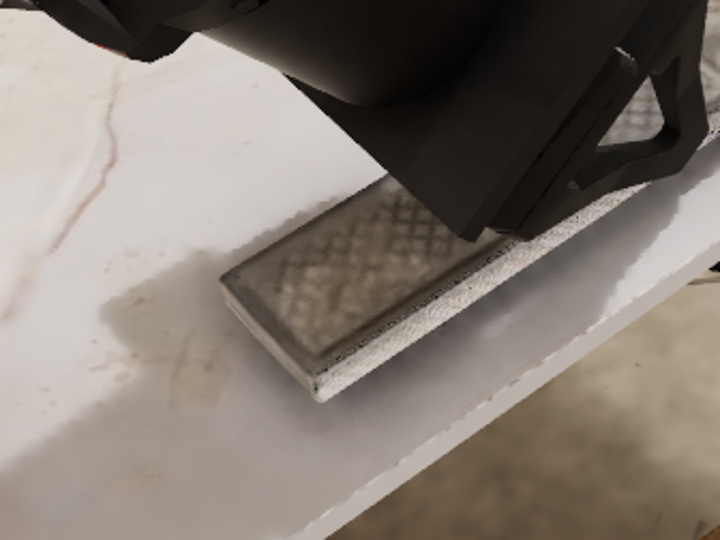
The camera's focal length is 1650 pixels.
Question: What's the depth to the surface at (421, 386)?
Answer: about 15.4 inches

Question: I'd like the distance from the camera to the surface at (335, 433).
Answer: about 15.2 inches

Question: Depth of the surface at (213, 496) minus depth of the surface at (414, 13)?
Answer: about 2.8 inches

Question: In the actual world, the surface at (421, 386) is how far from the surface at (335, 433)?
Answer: about 0.9 inches

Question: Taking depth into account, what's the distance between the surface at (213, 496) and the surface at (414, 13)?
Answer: about 5.1 inches

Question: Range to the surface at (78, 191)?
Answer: about 17.7 inches

